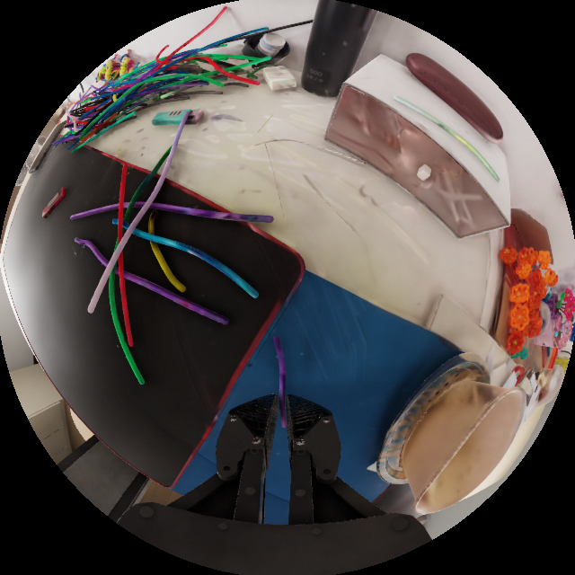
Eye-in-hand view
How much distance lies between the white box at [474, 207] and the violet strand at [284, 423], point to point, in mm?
291
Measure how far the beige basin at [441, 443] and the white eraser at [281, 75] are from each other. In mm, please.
473
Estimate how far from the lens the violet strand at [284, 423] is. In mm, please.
145
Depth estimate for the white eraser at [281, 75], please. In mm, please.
172
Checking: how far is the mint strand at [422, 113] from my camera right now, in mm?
104
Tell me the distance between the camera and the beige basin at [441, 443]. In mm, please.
102
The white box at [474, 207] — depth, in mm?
138
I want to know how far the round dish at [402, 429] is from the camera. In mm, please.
151
